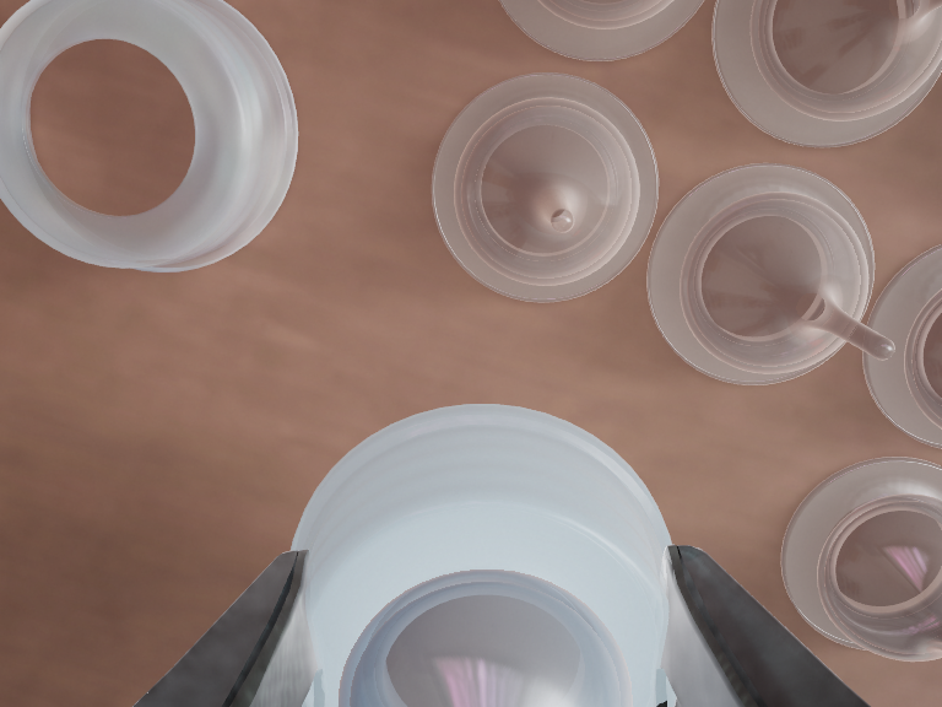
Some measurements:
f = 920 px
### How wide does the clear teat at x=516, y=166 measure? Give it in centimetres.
3.5 cm

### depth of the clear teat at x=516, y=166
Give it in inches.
4.9 in

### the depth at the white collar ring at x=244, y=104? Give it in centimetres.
12.5 cm

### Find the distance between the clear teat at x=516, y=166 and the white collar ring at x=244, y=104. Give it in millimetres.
38 mm

